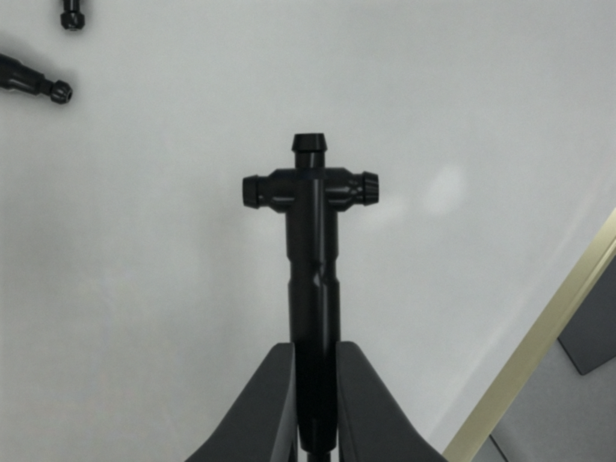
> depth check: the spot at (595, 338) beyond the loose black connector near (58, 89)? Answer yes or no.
yes
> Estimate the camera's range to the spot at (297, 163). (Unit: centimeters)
Roughly 11.0 centimeters from the viewpoint.
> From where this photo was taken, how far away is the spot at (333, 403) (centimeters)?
It's about 11.2 centimeters away.
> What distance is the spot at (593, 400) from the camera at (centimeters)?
The depth is 91.7 centimeters.
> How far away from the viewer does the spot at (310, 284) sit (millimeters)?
109 millimeters from the camera.
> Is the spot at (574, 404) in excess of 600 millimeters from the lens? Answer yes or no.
yes
